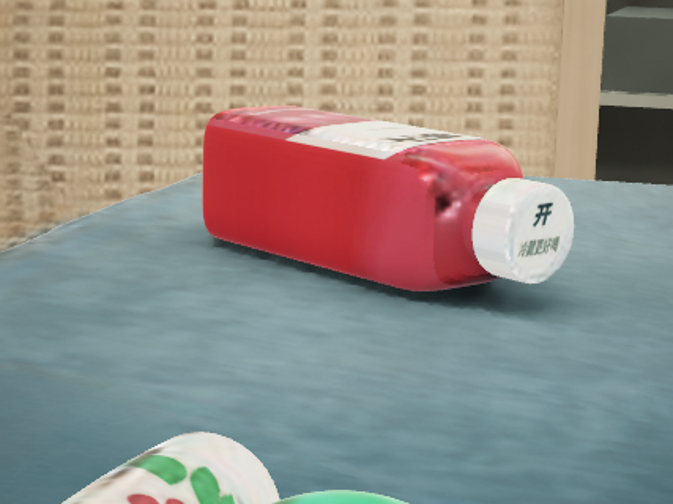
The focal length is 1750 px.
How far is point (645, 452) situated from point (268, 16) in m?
0.740

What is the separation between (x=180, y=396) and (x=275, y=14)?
679 mm

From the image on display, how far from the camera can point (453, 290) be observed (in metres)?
0.722

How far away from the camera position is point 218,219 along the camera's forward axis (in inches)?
31.29

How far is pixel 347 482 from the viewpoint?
18.97 inches

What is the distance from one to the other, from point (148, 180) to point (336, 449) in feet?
2.437

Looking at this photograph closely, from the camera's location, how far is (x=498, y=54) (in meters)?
1.203

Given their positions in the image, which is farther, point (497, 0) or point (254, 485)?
point (497, 0)

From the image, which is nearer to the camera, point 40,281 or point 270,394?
point 270,394

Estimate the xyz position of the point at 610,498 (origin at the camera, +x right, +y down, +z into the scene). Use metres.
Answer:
(0.075, 0.067, 0.474)

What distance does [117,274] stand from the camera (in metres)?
0.736

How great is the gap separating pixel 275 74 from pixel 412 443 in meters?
0.722

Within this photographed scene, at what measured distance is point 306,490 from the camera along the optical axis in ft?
1.558

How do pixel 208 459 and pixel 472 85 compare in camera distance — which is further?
pixel 472 85

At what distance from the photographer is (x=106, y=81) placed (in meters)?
1.222

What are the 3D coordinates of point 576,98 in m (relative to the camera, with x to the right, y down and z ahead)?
(0.165, -0.106, 1.203)

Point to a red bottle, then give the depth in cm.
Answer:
(391, 174), 70.0 cm

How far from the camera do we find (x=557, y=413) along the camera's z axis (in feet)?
1.812
